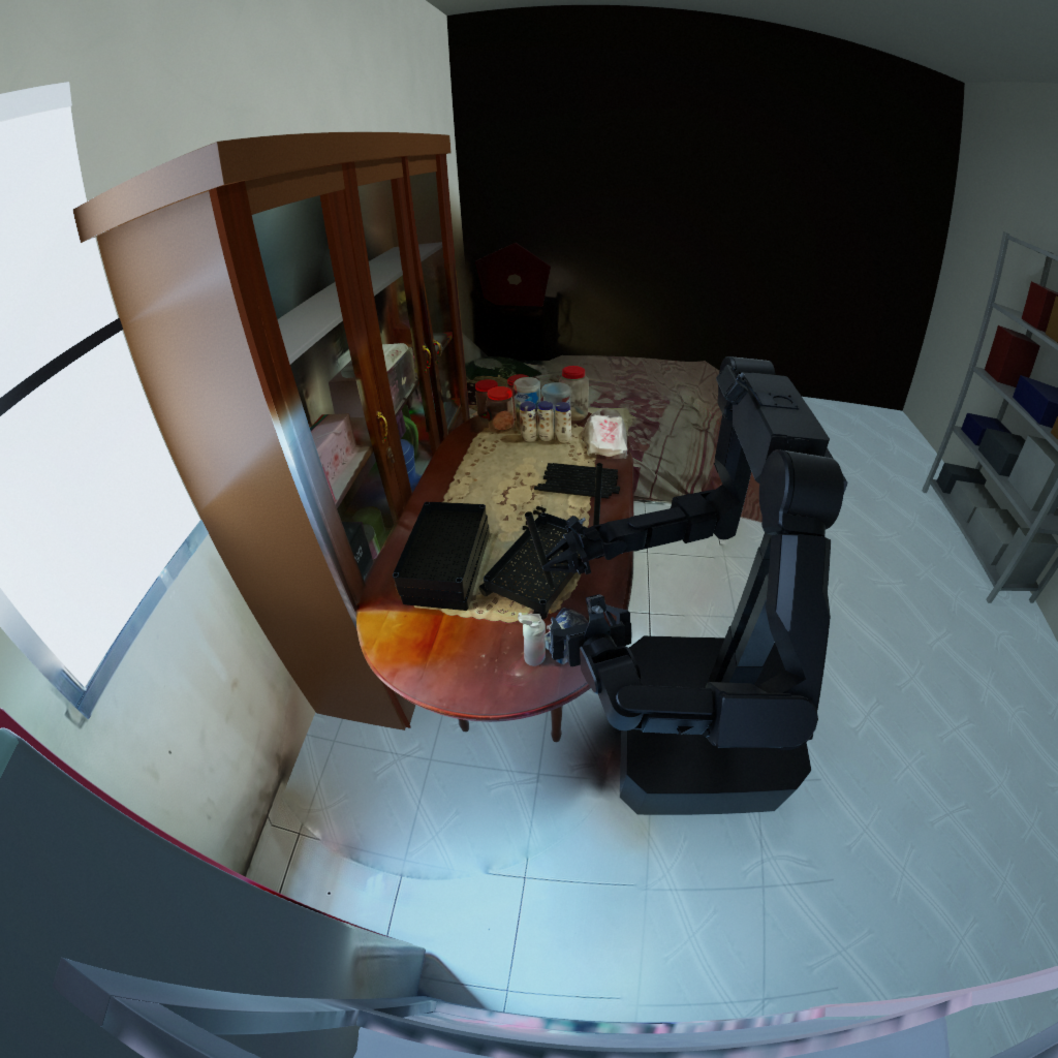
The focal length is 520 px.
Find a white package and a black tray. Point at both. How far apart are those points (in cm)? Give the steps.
White package: pixel (598, 442), depth ≈ 185.6 cm
Black tray: pixel (413, 538), depth ≈ 145.4 cm
Gap in the image plane ≈ 66.9 cm
Depth gap = 185.6 − 145.4 = 40.2 cm
Total distance = √(gap in the image plane² + depth gap²) = √(66.9² + 40.2²) = 78.0 cm
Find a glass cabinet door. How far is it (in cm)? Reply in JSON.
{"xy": [306, 446], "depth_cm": 107.0}
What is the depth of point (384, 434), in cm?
147.3
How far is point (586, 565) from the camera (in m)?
1.202
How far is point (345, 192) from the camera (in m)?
1.055
